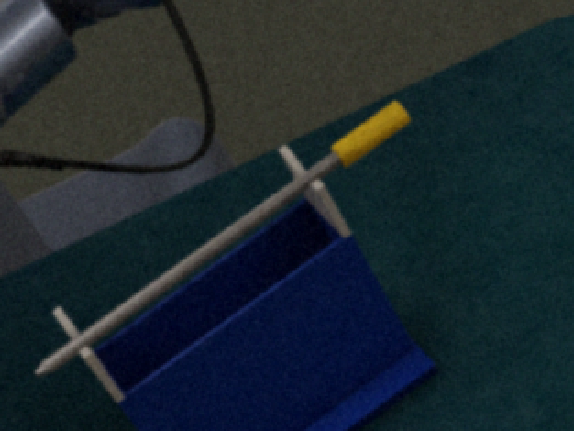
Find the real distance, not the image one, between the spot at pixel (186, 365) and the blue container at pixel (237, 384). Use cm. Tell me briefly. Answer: Best guess: 3.8 cm.
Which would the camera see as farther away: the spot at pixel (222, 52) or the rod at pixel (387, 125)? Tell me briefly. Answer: The spot at pixel (222, 52), by depth.
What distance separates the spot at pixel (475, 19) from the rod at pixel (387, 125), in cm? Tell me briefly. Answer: About 146.2 cm.
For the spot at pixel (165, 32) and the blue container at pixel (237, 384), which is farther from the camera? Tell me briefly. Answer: That's the spot at pixel (165, 32).
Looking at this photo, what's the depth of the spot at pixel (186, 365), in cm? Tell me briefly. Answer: About 99.9 cm from the camera.
